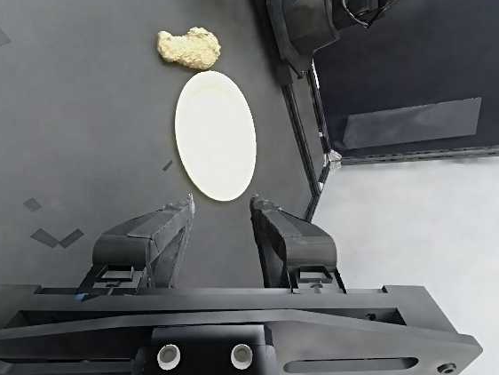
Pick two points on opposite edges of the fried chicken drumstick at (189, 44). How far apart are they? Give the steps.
Physical size ≈ 4.2 cm
Edges: (189, 31), (189, 65)
Size in the image = 65 − 31 = 34 px
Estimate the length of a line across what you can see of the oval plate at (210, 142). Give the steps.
Physical size ≈ 17.2 cm
Edges: (215, 72), (215, 199)
Size in the image = 199 − 72 = 127 px
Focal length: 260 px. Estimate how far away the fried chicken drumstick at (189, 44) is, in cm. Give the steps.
Distance = focal length × physical size / size in the image = 260 × 4.2 / 34 = 32.1 cm
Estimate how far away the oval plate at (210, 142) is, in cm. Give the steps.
Distance = focal length × physical size / size in the image = 260 × 17.2 / 127 = 35.2 cm
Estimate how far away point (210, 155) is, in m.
0.36
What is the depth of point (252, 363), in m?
0.05
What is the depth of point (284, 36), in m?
0.45
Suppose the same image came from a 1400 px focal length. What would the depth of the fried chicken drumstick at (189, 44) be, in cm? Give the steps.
Distance = focal length × physical size / size in the image = 1400 × 4.2 / 34 = 172.9 cm
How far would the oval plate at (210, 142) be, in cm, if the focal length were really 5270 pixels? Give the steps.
Distance = focal length × physical size / size in the image = 5270 × 17.2 / 127 = 713.7 cm
